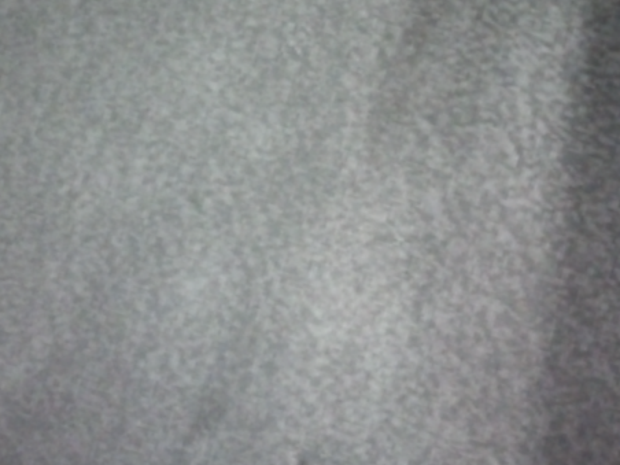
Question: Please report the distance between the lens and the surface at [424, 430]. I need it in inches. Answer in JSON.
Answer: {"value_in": 8.9}

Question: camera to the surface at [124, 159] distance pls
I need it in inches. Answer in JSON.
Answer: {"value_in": 9.1}

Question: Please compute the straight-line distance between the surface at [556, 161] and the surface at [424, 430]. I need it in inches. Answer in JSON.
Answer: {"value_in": 2.5}

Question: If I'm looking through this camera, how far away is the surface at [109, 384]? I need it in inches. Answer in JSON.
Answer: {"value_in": 9.1}

